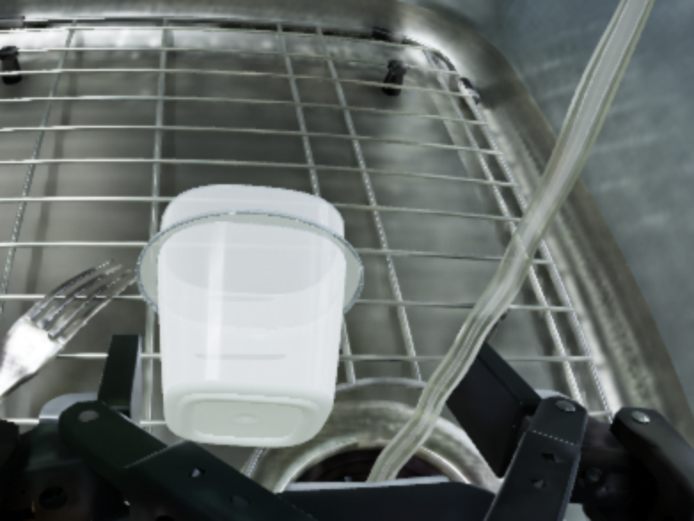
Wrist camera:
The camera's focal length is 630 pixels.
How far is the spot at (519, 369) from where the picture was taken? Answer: Approx. 0.274 m
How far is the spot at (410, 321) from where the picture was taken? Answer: Approx. 0.285 m
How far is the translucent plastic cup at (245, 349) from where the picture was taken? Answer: Approx. 0.163 m
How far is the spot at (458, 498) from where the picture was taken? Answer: Approx. 0.099 m
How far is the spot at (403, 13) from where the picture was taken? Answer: Approx. 0.422 m
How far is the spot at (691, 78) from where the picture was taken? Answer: Approx. 0.243 m
